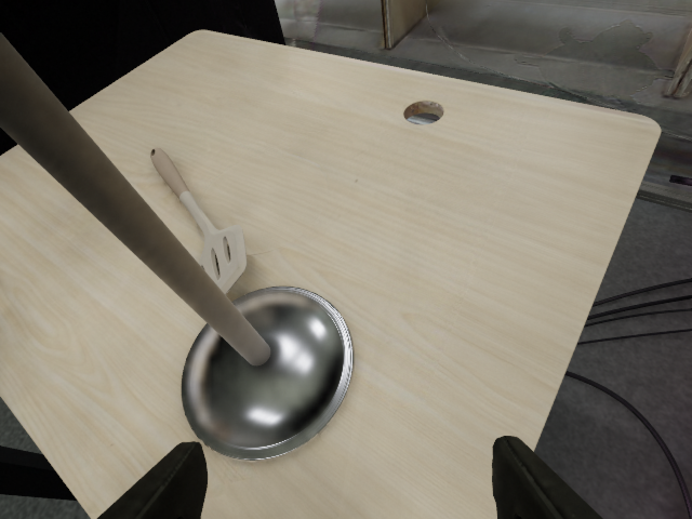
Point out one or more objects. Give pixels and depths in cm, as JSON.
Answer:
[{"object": "slotted spatula", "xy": [237, 240], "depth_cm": 34.9}, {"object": "utensil stand", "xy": [278, 374], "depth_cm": 29.5}]

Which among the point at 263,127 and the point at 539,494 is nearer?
the point at 539,494

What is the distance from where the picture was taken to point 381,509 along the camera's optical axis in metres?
0.25

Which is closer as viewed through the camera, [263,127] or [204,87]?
[263,127]

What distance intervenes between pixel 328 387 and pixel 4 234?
47.3 cm

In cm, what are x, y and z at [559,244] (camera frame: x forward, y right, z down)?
(34.6, 19.5, -1.3)

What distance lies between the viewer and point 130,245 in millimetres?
175

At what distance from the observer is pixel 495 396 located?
0.28m

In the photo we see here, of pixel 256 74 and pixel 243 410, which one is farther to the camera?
pixel 256 74

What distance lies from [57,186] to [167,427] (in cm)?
40.6

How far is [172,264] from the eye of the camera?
0.19 metres

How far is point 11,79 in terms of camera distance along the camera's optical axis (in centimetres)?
11.6

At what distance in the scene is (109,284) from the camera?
0.40 metres

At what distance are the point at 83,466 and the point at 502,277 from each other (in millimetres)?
375

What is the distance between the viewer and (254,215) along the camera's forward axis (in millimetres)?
428

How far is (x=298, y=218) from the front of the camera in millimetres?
414

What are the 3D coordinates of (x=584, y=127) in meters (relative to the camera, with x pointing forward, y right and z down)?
(0.430, 0.271, -0.151)

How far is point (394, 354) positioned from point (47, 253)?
0.42 metres
